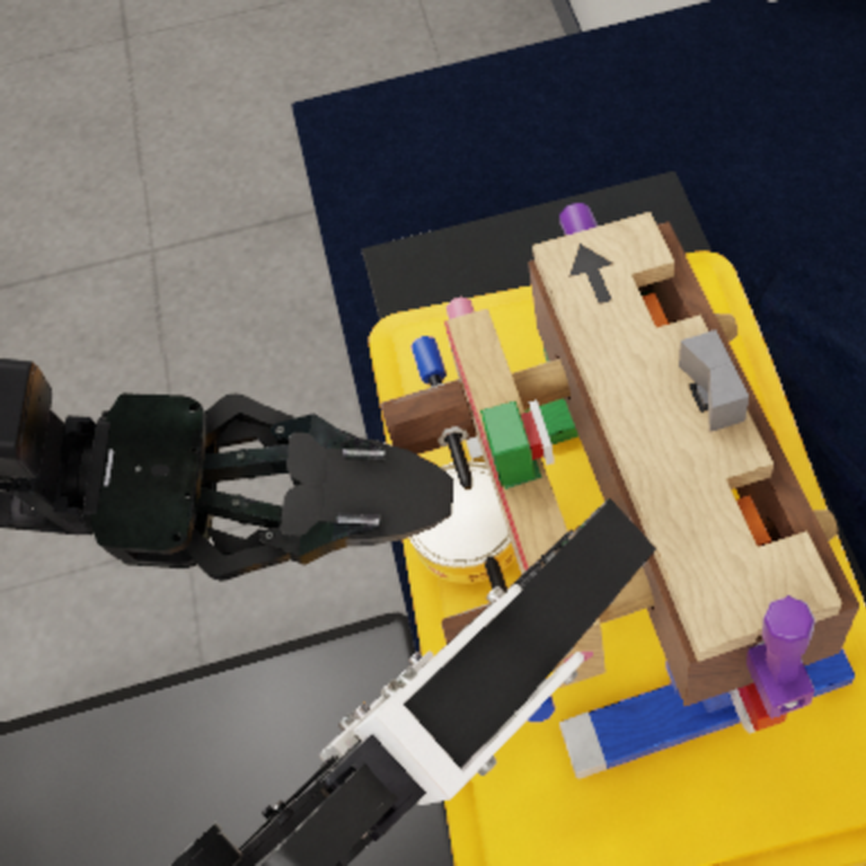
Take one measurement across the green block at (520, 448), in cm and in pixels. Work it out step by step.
Real span: about 4.2 cm
Endpoints: (507, 402), (529, 478)
Apparent span = sqrt((529 - 507)^2 + (478 - 402)^2) = 79 px
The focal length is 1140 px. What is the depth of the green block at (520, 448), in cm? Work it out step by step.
Depth = focal length * real span / apparent span = 1140 * 4.2 / 79 = 60.6 cm
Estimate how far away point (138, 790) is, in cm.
127.9
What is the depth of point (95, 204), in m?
2.11
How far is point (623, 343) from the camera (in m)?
0.62
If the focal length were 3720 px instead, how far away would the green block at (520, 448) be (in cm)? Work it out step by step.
Depth = focal length * real span / apparent span = 3720 * 4.2 / 79 = 197.8 cm
